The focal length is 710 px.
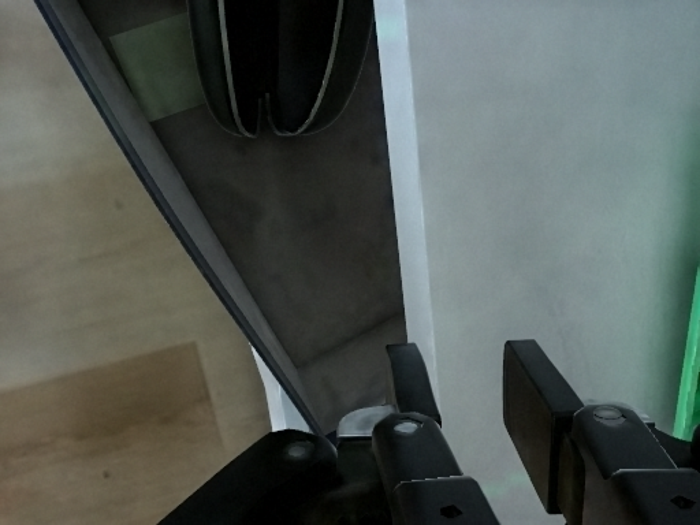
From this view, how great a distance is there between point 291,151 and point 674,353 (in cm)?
24.0

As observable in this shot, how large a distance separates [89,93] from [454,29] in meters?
0.154

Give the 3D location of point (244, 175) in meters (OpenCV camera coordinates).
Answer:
(-0.063, -0.052, 0.424)

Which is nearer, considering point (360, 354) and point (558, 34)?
point (558, 34)

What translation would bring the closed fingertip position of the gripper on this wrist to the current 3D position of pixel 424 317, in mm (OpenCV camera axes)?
(1, -7, 93)

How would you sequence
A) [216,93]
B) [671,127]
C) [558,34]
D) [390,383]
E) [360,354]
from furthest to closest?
[360,354]
[216,93]
[671,127]
[558,34]
[390,383]

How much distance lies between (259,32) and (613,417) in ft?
1.089

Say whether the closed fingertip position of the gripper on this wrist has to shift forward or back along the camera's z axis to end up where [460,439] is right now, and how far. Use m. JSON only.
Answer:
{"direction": "forward", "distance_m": 0.106}

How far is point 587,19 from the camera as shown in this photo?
0.767 ft

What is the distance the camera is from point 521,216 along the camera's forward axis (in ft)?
0.820

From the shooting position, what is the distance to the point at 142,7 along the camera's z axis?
0.385m

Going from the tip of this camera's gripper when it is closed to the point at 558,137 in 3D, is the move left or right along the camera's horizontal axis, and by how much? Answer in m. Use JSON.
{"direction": "right", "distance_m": 0.046}

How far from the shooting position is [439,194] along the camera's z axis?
0.783ft

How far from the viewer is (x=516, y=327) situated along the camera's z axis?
0.264 m

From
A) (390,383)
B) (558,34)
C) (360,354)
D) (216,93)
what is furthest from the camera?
(360,354)

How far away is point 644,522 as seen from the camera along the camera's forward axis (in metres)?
0.089

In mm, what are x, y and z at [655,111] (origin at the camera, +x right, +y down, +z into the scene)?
(109, -54, 252)

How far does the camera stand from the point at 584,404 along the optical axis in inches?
5.39

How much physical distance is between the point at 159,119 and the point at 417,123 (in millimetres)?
222

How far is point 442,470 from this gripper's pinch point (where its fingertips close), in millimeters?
62

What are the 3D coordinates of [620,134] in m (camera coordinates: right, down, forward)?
(0.096, -0.045, 0.251)

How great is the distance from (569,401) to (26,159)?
29.78 inches

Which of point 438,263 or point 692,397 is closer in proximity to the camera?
point 438,263

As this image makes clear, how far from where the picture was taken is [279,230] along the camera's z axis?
0.439 metres

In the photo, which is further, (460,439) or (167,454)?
(167,454)

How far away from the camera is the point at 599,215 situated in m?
0.259

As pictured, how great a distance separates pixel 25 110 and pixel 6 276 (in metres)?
0.189
